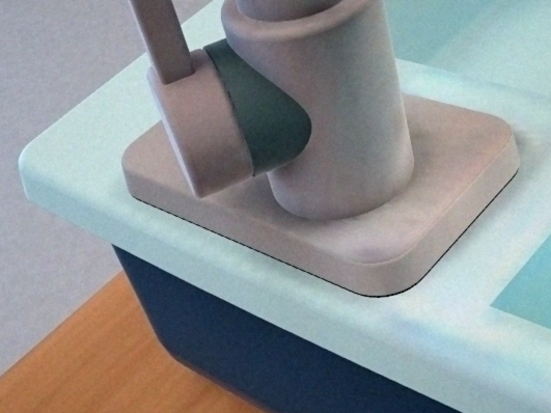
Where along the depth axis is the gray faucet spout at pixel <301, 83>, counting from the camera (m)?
~0.159 m
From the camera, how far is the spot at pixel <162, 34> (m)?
~0.156 m
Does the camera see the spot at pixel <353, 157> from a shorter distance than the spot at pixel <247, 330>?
Yes
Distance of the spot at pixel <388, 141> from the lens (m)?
~0.171 m
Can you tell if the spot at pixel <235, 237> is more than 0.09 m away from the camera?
Yes
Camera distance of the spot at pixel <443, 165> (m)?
~0.182 m
